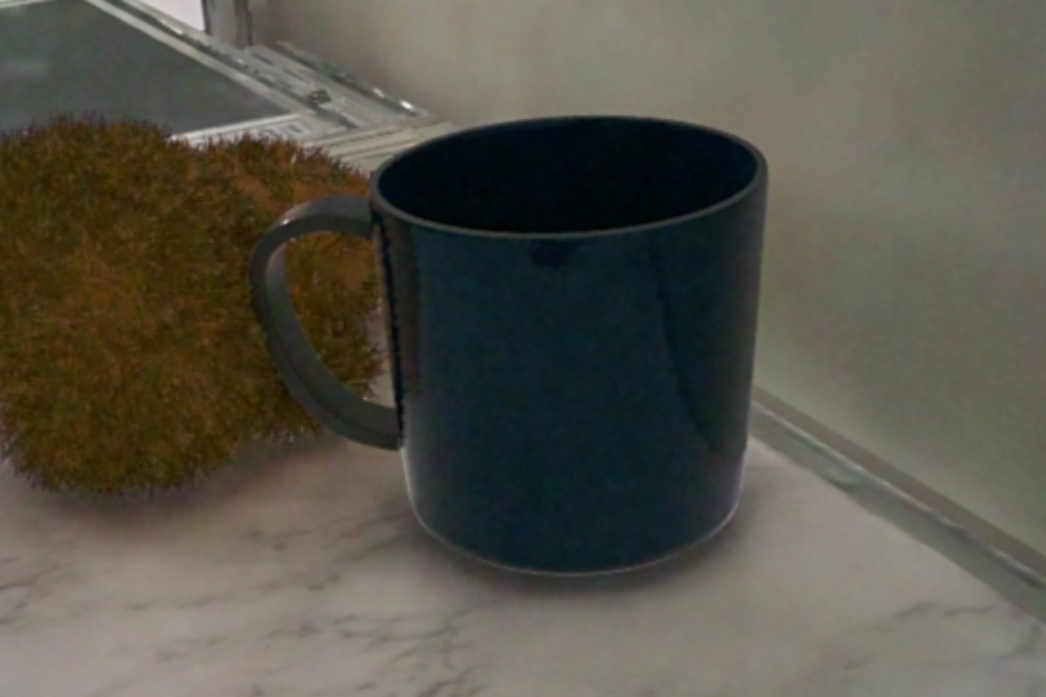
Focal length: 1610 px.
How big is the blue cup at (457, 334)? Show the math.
Physical size ~ 12.0 cm
Opposite edges: (256, 319), (754, 357)
Size in pixels = sqrt((754 - 256)**2 + (357 - 319)**2) = 499 px
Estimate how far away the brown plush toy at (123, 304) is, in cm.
41.3
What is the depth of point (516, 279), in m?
0.33
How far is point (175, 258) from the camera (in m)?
0.39
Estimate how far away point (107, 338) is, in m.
0.39
